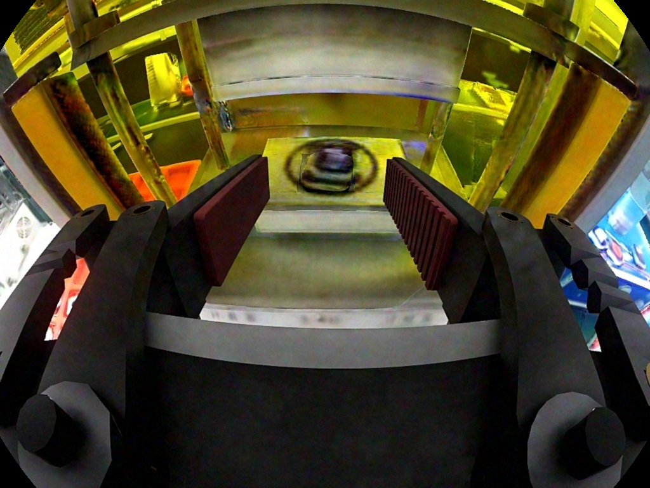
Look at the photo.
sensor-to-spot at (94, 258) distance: 4.4 centimeters
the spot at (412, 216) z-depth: 8.0 centimeters
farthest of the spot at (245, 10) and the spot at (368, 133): the spot at (368, 133)
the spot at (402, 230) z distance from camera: 9.1 centimeters
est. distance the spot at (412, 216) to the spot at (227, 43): 12.5 centimeters
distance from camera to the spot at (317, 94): 30.3 centimeters
